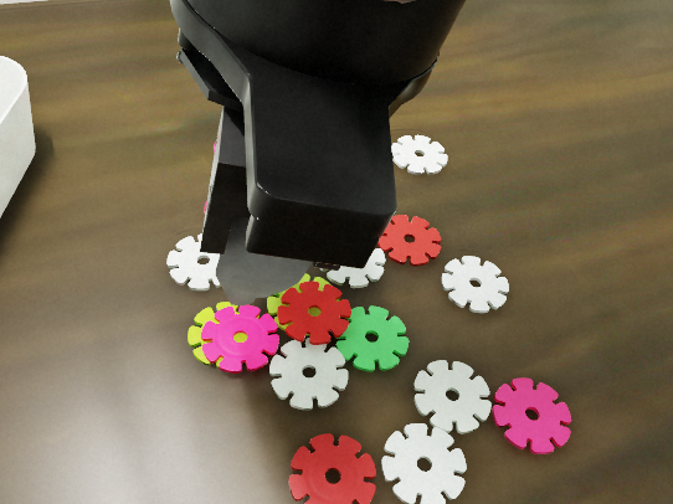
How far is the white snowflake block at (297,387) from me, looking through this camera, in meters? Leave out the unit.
0.238

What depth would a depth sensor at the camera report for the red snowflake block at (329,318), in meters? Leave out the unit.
0.258

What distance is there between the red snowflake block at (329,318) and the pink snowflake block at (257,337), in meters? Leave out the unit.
0.032

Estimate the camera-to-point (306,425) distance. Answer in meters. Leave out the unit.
0.231

